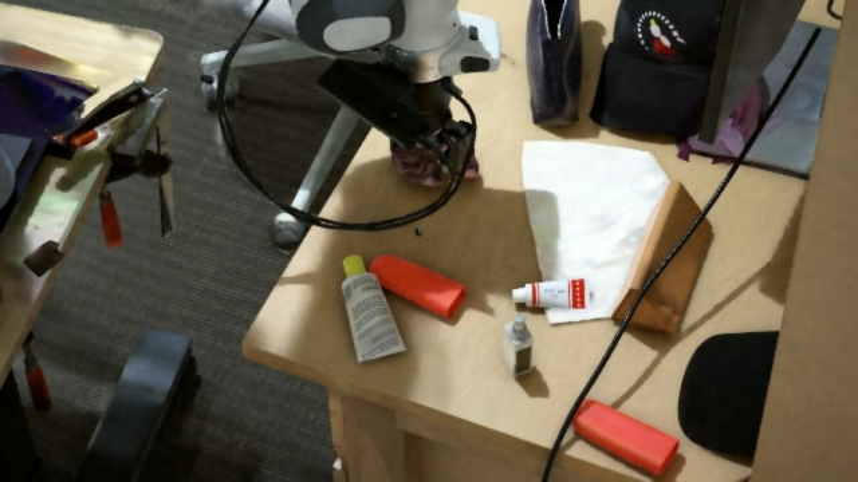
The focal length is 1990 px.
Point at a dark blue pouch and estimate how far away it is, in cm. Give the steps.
Position in the image: (557, 99)
Opposite edges: (525, 62), (583, 62)
Apparent span = 583 - 525 = 58 px
True span: about 7.0 cm
Depth = focal length * true span / apparent span = 1990 * 7.0 / 58 = 240.2 cm
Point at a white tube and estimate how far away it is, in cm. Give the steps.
Position in the image: (361, 291)
Opposite edges: (350, 320), (389, 310)
Apparent span = sqrt((389 - 350)^2 + (320 - 310)^2) = 40 px
True span: about 4.4 cm
Depth = focal length * true span / apparent span = 1990 * 4.4 / 40 = 218.9 cm
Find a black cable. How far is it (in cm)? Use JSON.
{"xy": [810, 43], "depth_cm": 213.5}
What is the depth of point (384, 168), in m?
2.30
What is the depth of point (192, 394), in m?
3.04
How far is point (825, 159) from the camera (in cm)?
159.2
